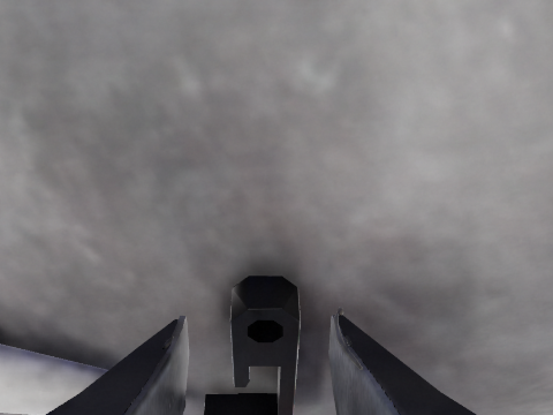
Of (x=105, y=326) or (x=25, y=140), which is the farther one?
(x=105, y=326)

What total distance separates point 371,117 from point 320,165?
0.044 feet

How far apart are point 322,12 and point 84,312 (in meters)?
0.090

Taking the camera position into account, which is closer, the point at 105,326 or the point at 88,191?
the point at 88,191

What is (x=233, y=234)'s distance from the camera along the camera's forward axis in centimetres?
11.1

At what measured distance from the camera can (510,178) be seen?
103 mm

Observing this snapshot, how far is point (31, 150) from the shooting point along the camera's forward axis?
0.316 ft

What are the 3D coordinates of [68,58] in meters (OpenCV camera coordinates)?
(-0.035, -0.025, 0.085)

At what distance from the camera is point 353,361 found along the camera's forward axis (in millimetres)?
91

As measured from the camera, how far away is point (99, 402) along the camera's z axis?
0.076 meters

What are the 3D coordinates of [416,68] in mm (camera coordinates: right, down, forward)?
(24, -23, 88)

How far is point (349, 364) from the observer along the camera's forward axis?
0.095 metres

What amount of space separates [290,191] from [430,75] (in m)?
0.034

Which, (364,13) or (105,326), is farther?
(105,326)

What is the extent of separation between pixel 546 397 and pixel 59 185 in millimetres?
144

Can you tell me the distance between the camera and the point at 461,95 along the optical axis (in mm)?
91

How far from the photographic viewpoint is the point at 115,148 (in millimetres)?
96
